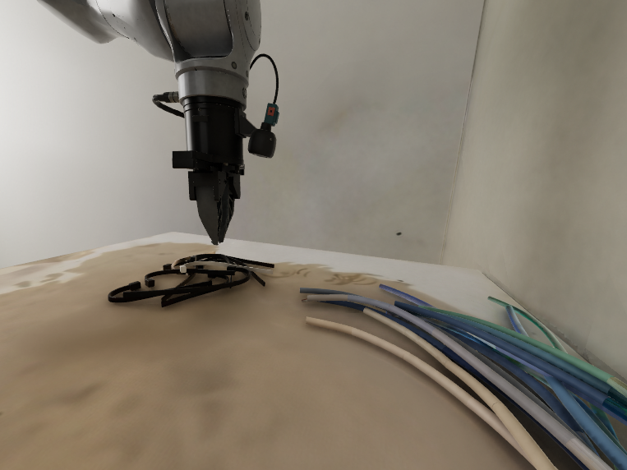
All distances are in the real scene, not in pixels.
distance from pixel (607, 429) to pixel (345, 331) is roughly 133 mm
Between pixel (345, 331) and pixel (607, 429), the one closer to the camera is pixel (607, 429).
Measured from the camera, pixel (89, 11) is 315 mm away.
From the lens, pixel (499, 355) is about 201 mm away.
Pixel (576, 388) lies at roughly 162 mm from the camera.
